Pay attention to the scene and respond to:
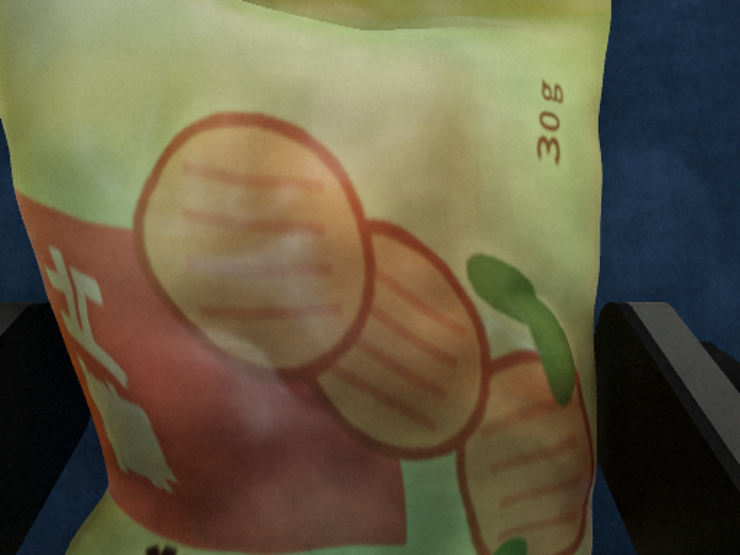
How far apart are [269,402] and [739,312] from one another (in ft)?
0.396

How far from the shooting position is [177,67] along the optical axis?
6.4 centimetres

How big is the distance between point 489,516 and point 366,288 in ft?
0.106

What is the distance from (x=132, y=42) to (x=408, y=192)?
0.035 m

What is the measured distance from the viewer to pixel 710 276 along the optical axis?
133 millimetres

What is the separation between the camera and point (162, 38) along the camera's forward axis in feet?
0.213

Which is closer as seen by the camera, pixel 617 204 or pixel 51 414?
pixel 51 414

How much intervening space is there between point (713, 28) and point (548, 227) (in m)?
0.104

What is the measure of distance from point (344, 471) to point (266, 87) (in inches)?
1.70

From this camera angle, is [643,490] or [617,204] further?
[617,204]

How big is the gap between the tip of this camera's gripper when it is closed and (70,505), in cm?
8.9

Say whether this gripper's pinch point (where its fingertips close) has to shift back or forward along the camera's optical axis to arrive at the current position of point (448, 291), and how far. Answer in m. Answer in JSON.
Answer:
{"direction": "back", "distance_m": 0.019}

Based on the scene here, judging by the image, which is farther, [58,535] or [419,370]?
[58,535]

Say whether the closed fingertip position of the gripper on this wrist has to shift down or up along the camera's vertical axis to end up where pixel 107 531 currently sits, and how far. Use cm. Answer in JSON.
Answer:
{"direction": "down", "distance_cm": 2.0}

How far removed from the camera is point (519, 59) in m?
0.079

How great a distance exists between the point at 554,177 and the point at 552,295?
0.015 meters

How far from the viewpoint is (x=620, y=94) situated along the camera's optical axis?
0.443 feet

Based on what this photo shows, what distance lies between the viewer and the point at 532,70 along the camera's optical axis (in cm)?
7.9

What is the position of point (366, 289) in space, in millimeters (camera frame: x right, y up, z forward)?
(0, -1, 60)

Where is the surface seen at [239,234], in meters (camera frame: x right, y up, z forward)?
(-0.013, 0.004, 0.057)

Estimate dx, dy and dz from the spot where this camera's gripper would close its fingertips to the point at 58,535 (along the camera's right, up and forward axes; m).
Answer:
(-0.065, -0.048, 0.047)

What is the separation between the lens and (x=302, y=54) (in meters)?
0.067

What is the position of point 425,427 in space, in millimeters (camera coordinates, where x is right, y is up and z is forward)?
(6, -17, 65)

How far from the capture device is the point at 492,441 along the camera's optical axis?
67mm

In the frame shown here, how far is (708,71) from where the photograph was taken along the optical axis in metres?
0.135
